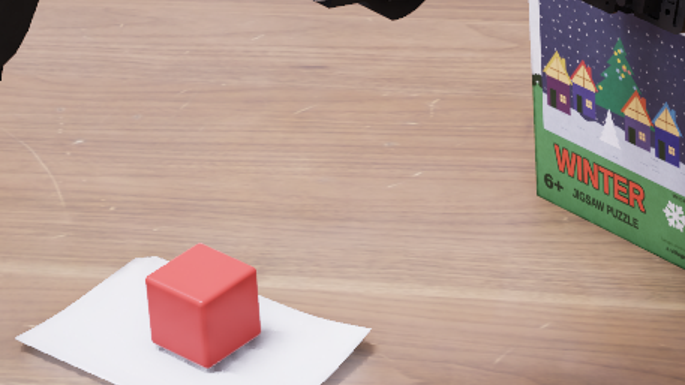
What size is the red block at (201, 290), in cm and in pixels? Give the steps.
Physical size ≈ 6.6 cm
Opposite edges: (197, 244), (209, 366)
Apparent size = √((209 - 197)² + (366 - 244)²) = 123 px
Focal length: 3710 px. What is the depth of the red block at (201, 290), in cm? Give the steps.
Depth = focal length × physical size / apparent size = 3710 × 6.6 / 123 = 199.1 cm
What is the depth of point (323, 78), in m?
2.123
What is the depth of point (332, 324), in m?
1.898
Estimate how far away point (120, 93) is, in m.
2.115
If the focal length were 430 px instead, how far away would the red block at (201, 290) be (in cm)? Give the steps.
Depth = focal length × physical size / apparent size = 430 × 6.6 / 123 = 23.1 cm
